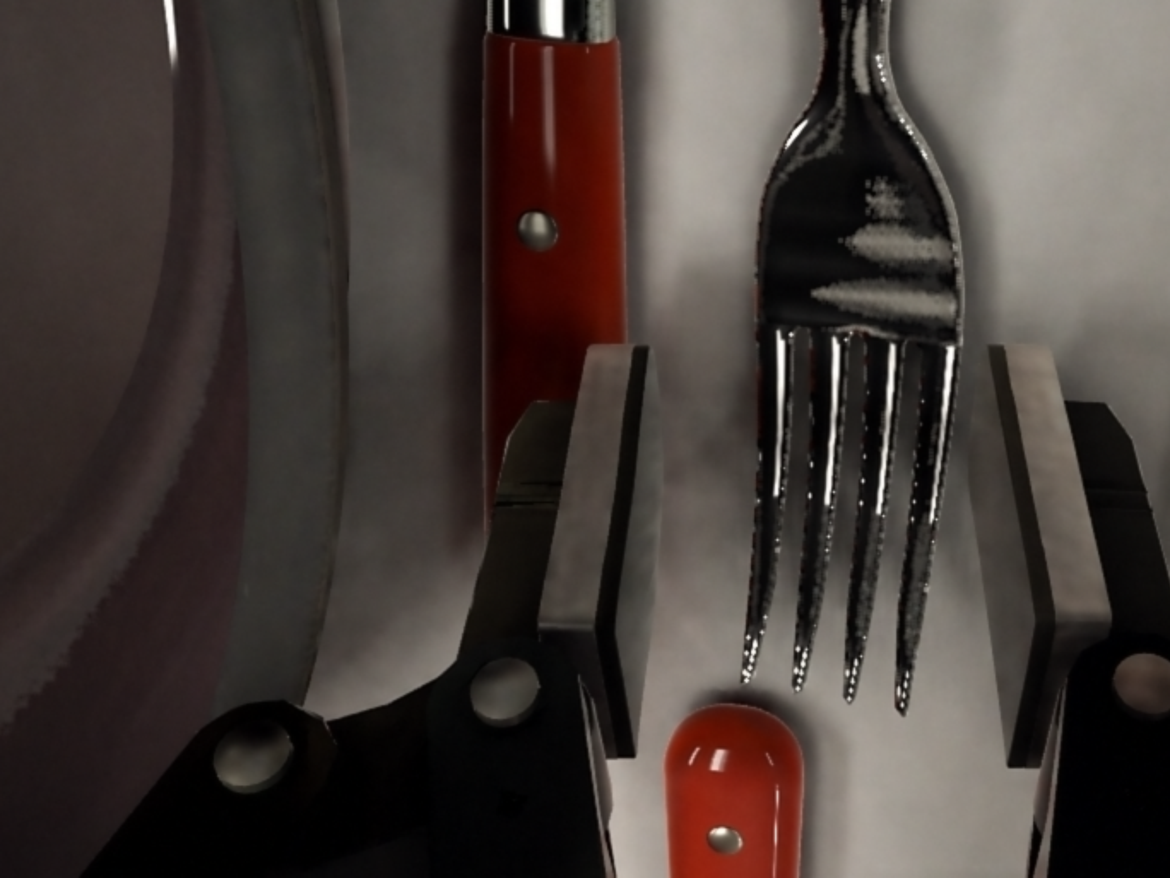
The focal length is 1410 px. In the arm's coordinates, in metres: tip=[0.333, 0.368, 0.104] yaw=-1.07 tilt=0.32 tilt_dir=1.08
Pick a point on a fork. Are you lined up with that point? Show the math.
Fork: at (852, 221)
Going straight down, the gripper lands at: (828, 359)
Gap right in the image ~ 0.002 m
Gap up in the image ~ 0.017 m
Image right, in the arm's axes = (cos(yaw), sin(yaw)) = (cos(-1.07), sin(-1.07)) = (0.480, -0.877)
Image up, in the arm's axes = (-sin(yaw), cos(yaw)) = (0.877, 0.480)
Move = gap right * image right + gap up * image up = 0.002 * (0.480, -0.877) + 0.017 * (0.877, 0.480) = (0.016, 0.006) m
New position = tip + move = (0.333, 0.368) + (0.016, 0.006) = (0.349, 0.374) m
Distance to move = sqrt(0.016**2 + 0.006**2) = 0.017 m
Lined up (within 0.02 m)? 0.017 < 0.02, so yes
